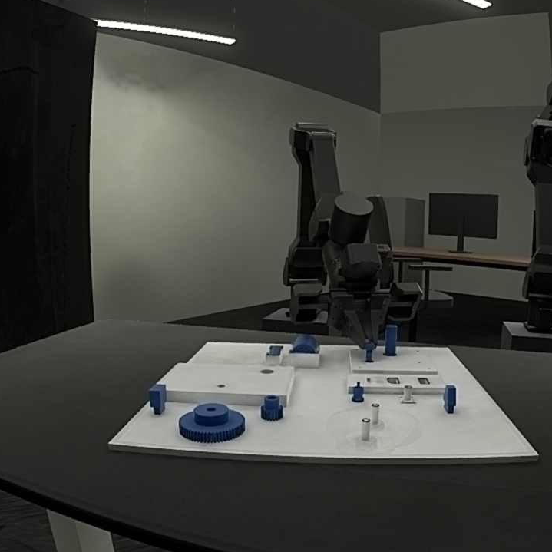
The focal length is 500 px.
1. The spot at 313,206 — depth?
approximately 99.4 centimetres
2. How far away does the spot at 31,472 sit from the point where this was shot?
approximately 36.4 centimetres
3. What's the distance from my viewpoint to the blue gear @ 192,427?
approximately 43.3 centimetres
